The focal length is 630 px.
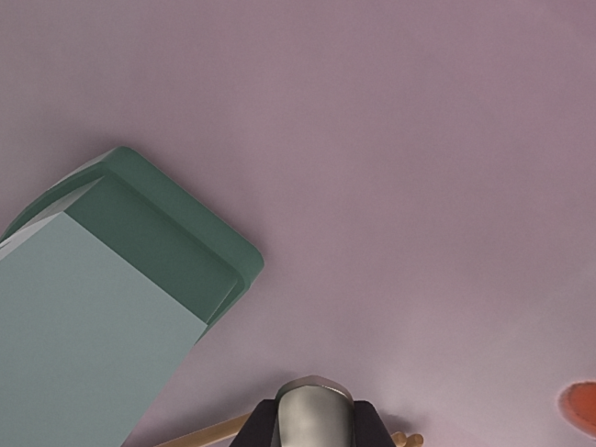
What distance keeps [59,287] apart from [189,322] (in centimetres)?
2.8

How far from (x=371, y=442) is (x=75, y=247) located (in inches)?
3.11

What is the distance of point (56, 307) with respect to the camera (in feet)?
0.425

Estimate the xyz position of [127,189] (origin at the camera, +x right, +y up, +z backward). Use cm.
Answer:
(-4.0, 0.8, -15.1)

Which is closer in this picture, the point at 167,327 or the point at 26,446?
the point at 26,446

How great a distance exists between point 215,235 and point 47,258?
0.037m

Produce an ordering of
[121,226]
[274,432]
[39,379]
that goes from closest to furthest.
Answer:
[274,432]
[39,379]
[121,226]

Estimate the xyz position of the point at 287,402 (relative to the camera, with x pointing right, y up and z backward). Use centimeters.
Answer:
(-0.2, -2.8, -10.1)

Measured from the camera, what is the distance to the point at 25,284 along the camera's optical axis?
0.424ft

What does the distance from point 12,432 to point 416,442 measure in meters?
0.103

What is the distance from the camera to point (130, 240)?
145mm

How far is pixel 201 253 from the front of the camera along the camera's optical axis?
5.99 inches

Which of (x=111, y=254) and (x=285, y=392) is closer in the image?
(x=285, y=392)

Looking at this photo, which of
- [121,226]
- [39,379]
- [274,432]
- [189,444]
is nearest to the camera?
[274,432]

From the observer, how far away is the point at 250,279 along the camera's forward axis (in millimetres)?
153

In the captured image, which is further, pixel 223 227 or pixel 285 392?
pixel 223 227

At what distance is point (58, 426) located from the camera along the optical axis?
11.9cm

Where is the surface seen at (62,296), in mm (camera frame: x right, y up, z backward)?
(-48, -15, -131)

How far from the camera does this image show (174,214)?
0.493 feet

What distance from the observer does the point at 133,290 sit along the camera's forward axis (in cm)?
13.9

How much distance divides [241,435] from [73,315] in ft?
0.176

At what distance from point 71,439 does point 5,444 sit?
0.42 inches

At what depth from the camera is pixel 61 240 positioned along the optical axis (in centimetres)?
13.7
